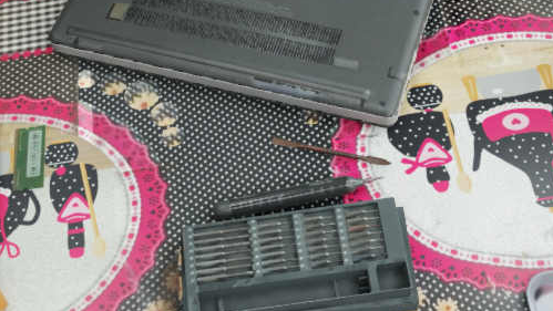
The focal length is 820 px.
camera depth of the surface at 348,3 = 32.5in
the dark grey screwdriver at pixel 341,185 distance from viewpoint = 28.8in
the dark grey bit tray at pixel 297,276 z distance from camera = 26.1in
